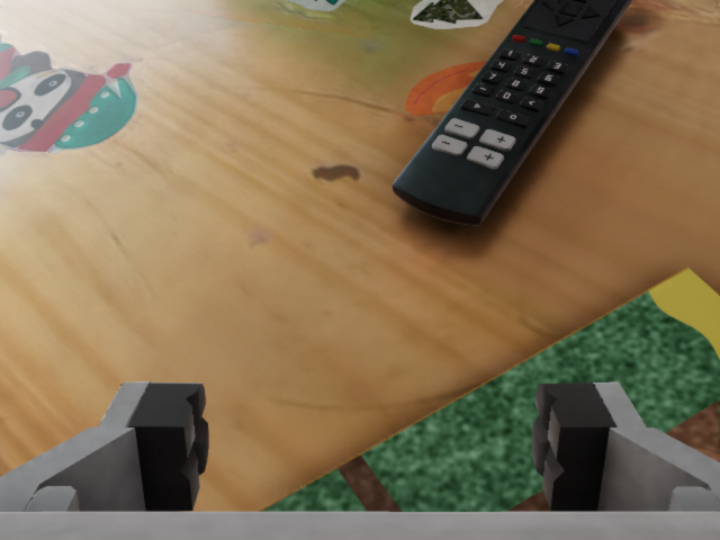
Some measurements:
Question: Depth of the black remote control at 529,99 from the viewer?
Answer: 30.3 centimetres

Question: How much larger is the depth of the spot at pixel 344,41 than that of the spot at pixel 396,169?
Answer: 5.8 centimetres

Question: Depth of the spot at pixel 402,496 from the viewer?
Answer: 22.0 centimetres

